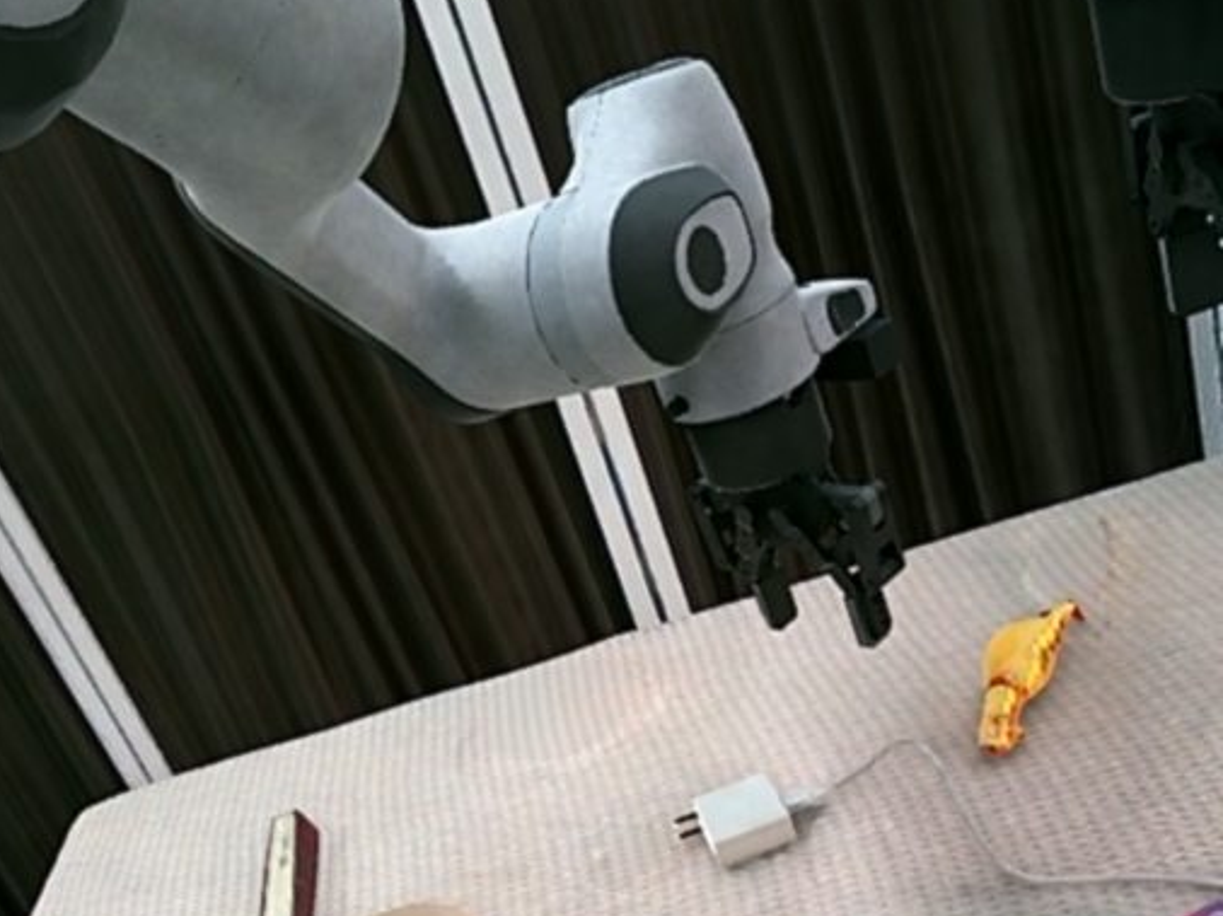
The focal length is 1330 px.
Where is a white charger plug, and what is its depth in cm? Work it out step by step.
Pixel: (745, 808)
Edges: (720, 789), (746, 857)
Size in pixels = sqrt((746 - 720)^2 + (857 - 789)^2) = 73 px
True size ≈ 5.0 cm
Distance = focal length * true size / size in pixels = 1330 * 5.0 / 73 = 91.1 cm
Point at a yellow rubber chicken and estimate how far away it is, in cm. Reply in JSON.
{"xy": [1026, 646], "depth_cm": 87.0}
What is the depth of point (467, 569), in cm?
136.8
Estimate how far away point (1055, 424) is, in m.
1.377
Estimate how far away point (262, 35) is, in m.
0.427
